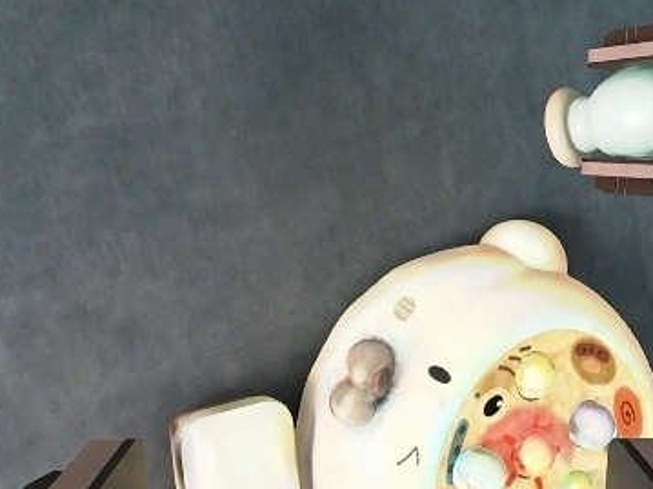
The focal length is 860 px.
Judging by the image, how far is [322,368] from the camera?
39.1cm

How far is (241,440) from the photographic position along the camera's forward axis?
358 mm

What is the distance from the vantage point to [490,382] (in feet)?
1.292

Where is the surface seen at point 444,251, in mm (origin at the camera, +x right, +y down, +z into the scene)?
(59, 4, 426)

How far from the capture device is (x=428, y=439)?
379 mm

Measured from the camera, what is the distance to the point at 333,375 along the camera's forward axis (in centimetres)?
38.5

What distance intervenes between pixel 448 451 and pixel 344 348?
0.066 meters

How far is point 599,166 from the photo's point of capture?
33.9cm

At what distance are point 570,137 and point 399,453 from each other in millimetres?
155

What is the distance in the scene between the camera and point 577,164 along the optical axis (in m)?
0.361

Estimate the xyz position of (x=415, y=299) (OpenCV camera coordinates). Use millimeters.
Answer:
(41, 25, 395)

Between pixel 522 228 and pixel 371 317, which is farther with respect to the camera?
pixel 522 228

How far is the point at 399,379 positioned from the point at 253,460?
2.89 inches

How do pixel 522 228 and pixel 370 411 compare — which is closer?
pixel 370 411

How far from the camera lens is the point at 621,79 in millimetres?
335

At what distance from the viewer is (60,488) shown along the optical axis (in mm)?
111

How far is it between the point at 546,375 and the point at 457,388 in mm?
48

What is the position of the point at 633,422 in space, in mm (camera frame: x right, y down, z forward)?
(162, 94, 445)

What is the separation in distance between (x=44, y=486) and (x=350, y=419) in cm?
26.5

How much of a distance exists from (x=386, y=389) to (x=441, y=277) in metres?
0.063
